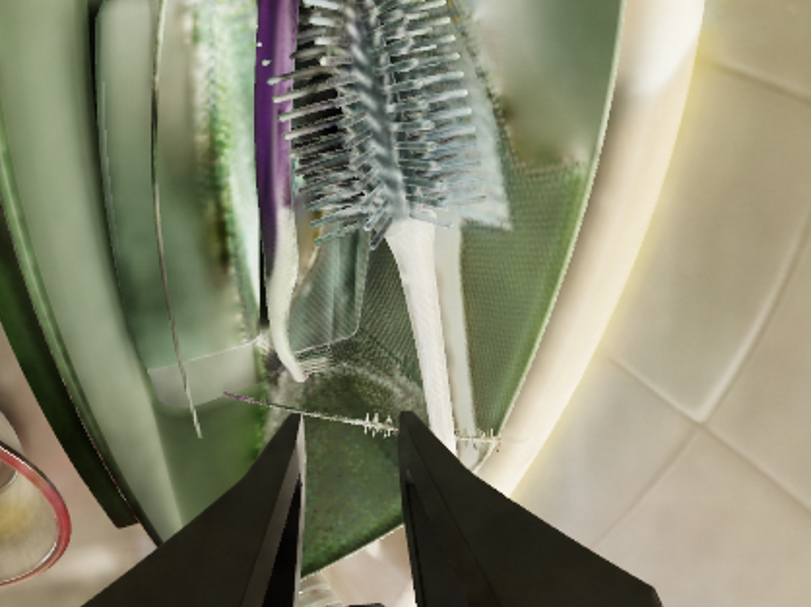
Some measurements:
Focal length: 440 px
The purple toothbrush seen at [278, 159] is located 0.070 m from the end effector's fingertips.
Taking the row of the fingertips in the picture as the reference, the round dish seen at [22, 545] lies below it.
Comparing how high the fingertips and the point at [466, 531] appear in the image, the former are higher.
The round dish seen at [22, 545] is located 0.392 m from the end effector's fingertips.
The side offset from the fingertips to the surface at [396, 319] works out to 0.019 m right.
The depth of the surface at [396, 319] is 0.168 m.
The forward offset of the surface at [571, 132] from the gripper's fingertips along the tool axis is 0.014 m.
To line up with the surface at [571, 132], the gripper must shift right.
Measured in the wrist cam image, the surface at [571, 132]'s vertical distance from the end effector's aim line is 0.072 m up.
